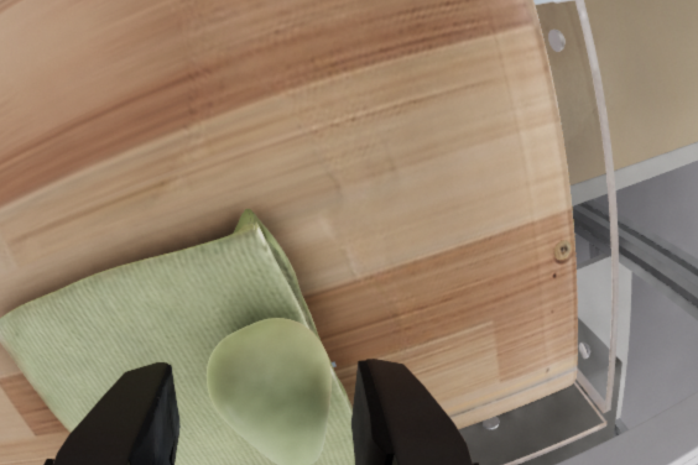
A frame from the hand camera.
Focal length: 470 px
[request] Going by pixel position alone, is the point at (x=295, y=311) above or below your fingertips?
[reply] In the photo, the point at (x=295, y=311) is above the fingertips.
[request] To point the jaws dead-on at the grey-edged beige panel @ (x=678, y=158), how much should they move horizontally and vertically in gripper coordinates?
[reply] Go 23.8 cm to the right and 4.9 cm up.
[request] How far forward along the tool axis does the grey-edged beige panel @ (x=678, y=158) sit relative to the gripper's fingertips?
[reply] Looks like 11.5 cm.
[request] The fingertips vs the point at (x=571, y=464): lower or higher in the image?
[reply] In the image, the fingertips appear higher than the point at (x=571, y=464).
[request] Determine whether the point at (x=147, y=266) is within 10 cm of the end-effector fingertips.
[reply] Yes
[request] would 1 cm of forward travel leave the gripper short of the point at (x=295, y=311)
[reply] Yes
